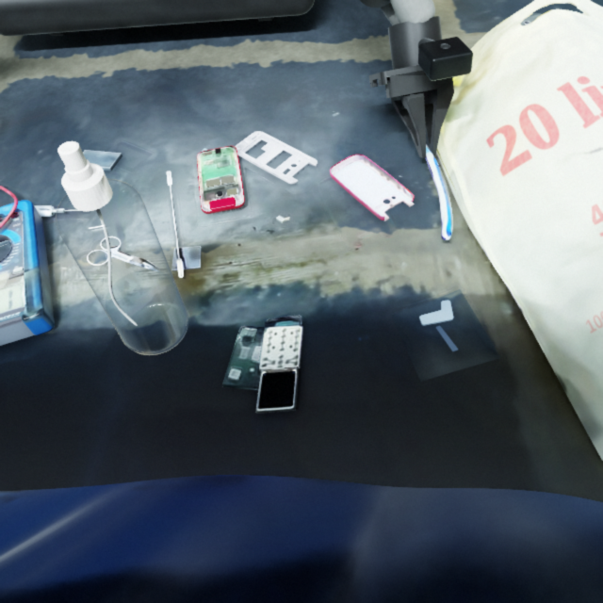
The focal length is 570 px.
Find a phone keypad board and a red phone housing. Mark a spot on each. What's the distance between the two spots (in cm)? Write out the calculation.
Phone keypad board: pixel (279, 350), depth ≈ 54.7 cm
Red phone housing: pixel (226, 197), depth ≈ 66.9 cm
Difference across the image ≈ 18.1 cm
Depth difference = 66.9 - 54.7 = 12.2 cm
Total distance = √(difference across the image² + depth difference²) = √(18.1² + 12.2²) = 21.8 cm
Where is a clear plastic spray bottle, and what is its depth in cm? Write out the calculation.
Position in the image: (112, 259)
Edges: (89, 284), (163, 253)
Size in the image = √((163 - 89)² + (284 - 253)²) = 80 px
True size ≈ 6.6 cm
Depth = focal length · true size / size in the image = 570 · 6.6 / 80 = 47.0 cm
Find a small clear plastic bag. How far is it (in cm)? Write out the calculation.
Position in the image: (432, 341)
Edges: (407, 350), (480, 323)
Size in the image = √((480 - 407)² + (350 - 323)²) = 78 px
True size ≈ 7.7 cm
Depth = focal length · true size / size in the image = 570 · 7.7 / 78 = 56.3 cm
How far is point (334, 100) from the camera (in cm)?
77.9
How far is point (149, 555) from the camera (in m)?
0.369
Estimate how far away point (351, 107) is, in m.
0.767
